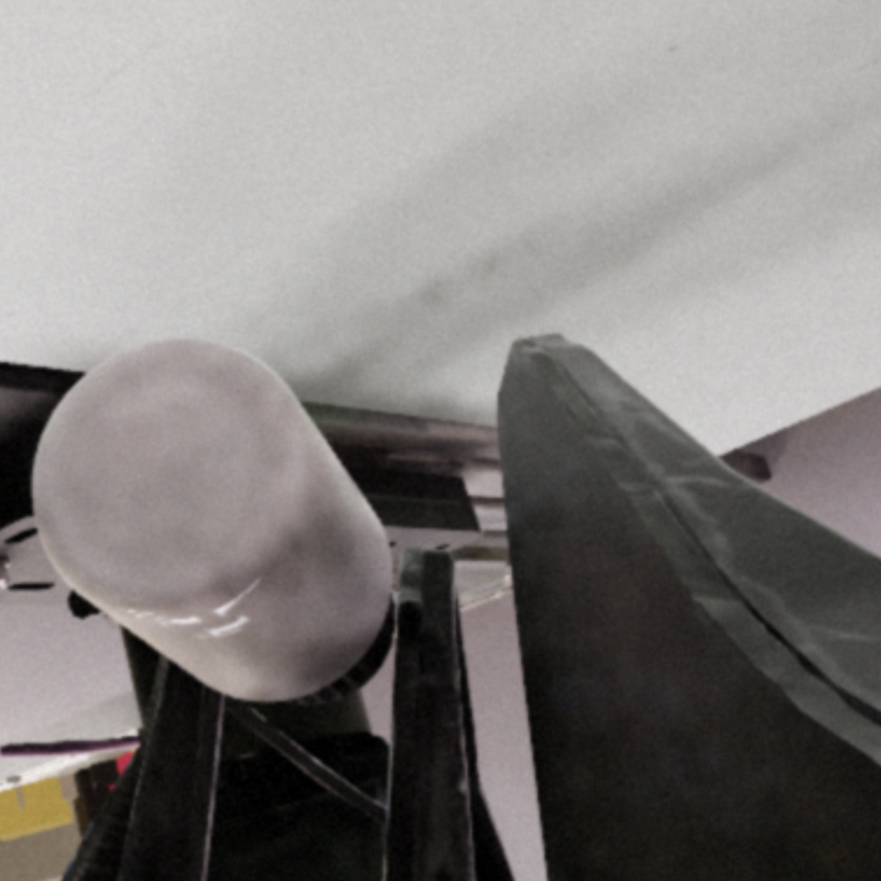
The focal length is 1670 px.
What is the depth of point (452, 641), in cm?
14.6
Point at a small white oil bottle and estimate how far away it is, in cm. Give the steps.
Position in the image: (157, 515)
Opposite edges: (135, 635), (300, 404)
Size in pixels = sqrt((300 - 135)**2 + (635 - 404)**2) = 284 px
True size ~ 1.9 cm
Distance from the camera = focal length * true size / size in pixels = 1670 * 1.9 / 284 = 11.2 cm
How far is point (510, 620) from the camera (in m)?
0.775
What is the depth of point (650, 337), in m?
0.486
